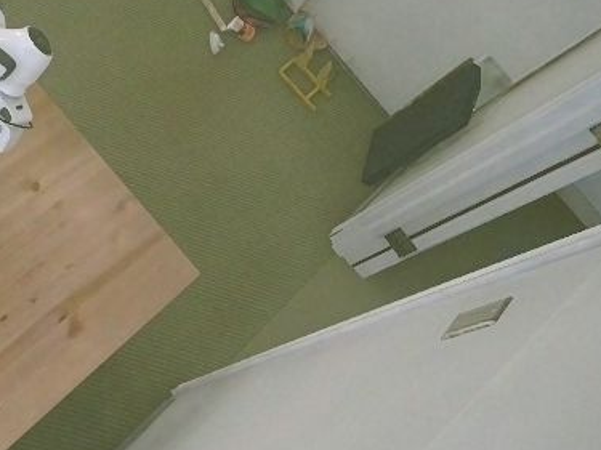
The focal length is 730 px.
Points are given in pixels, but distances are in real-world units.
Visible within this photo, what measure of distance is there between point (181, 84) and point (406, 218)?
1034 millimetres

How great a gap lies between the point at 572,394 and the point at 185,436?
1.222 metres

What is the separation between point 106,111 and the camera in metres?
2.687

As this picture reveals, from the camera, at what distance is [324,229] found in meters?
3.017

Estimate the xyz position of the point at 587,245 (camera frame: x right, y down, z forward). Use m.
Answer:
(0.397, 0.028, 1.117)

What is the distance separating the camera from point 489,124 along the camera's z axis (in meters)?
2.652

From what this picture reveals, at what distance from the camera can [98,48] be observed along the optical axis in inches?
108.63

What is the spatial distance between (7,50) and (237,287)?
156.4cm

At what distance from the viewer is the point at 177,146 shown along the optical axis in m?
2.794

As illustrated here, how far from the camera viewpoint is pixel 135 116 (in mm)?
2744

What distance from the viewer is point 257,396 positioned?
1.684 meters

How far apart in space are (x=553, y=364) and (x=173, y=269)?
1.089 meters

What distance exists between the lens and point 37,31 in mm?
1348

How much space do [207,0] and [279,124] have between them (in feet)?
2.039

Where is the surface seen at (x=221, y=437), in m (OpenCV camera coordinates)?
(-0.175, 0.464, 1.589)

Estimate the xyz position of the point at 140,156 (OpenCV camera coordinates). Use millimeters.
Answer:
(-611, -263, 2698)

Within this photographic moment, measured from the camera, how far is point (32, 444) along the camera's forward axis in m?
2.177
